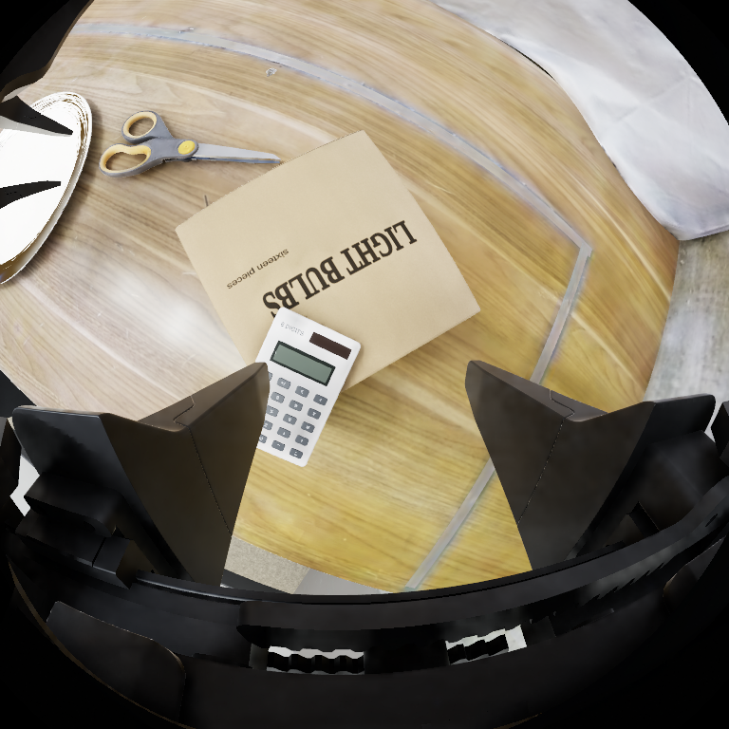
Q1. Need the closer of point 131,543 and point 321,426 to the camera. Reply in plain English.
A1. That would be point 131,543.

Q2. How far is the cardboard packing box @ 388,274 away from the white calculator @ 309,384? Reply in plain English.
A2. Around 8.5cm.

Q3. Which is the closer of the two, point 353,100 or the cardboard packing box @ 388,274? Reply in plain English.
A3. The cardboard packing box @ 388,274 is closer to the camera.

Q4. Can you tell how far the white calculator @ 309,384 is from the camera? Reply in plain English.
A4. Depth: 19.7cm.

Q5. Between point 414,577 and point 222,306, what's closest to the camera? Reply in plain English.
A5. That's point 222,306.

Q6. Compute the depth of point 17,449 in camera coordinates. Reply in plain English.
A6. Depth: 3.0cm.

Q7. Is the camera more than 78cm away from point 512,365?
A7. no

